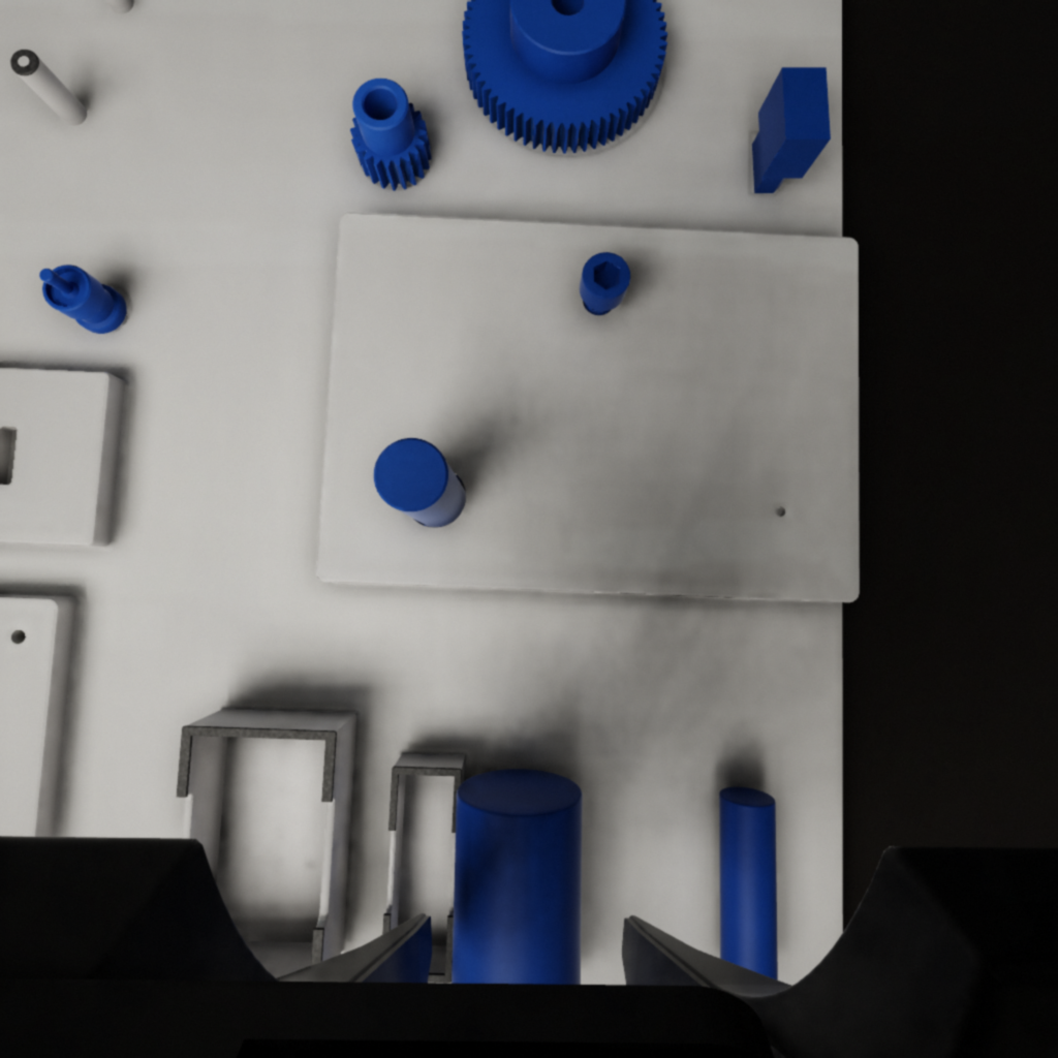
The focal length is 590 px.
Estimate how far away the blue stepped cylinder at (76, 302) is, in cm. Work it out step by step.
Physical span ~ 1.3 cm
Endpoints: (68, 317), (93, 277)
Apparent span = sqrt((93 - 68)**2 + (317 - 277)**2) = 47 px
Distance from the camera = focal length * physical span / apparent span = 590 * 1.3 / 47 = 16.3 cm
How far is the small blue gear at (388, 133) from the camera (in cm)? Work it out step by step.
Physical span ~ 2.2 cm
Endpoints: (354, 147), (423, 120)
Apparent span = sqrt((423 - 354)**2 + (147 - 120)**2) = 74 px
Distance from the camera = focal length * physical span / apparent span = 590 * 2.2 / 74 = 17.5 cm
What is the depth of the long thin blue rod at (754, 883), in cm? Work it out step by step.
Physical span ~ 1.5 cm
Endpoints: (719, 884), (776, 883)
Apparent span = sqrt((776 - 719)**2 + (884 - 883)**2) = 57 px
Distance from the camera = focal length * physical span / apparent span = 590 * 1.5 / 57 = 15.5 cm
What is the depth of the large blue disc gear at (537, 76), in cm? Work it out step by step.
Physical span ~ 5.8 cm
Endpoints: (467, 76), (658, 76)
Apparent span = 658 - 467 = 191 px
Distance from the camera = focal length * physical span / apparent span = 590 * 5.8 / 191 = 17.9 cm
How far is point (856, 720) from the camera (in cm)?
18.0
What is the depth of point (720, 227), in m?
0.184
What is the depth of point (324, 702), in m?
0.171
